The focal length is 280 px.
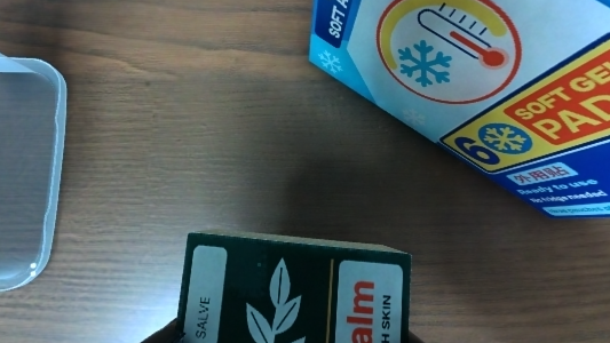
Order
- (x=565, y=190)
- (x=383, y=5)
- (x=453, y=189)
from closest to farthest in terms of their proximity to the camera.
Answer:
(x=383, y=5)
(x=565, y=190)
(x=453, y=189)

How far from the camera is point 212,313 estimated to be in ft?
0.23

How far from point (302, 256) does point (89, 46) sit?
196 millimetres

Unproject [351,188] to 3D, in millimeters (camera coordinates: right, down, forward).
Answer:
(27, 10, 166)

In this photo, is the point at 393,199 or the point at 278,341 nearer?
the point at 278,341

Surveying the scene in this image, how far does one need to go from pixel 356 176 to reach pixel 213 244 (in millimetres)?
109

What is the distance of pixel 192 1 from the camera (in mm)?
185

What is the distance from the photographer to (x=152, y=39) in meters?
0.18

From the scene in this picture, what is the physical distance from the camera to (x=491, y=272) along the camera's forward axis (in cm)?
16.0

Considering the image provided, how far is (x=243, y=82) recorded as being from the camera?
176 millimetres

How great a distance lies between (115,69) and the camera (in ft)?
0.57

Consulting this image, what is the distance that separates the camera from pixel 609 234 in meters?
0.17

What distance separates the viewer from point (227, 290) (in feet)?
0.23

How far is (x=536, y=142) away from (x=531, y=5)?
6.4 centimetres

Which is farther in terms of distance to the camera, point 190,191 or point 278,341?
point 190,191

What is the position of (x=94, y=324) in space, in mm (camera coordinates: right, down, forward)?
(-115, 83, 147)

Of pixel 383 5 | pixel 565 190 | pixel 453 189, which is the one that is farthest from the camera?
pixel 453 189

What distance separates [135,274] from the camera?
0.501ft

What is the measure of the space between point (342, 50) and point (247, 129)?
0.225 ft

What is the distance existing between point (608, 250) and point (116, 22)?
325mm

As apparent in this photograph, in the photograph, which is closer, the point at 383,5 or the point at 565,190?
the point at 383,5

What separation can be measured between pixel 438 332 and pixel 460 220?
0.208ft

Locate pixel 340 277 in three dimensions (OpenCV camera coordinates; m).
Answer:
(0.009, 0.028, 0.073)
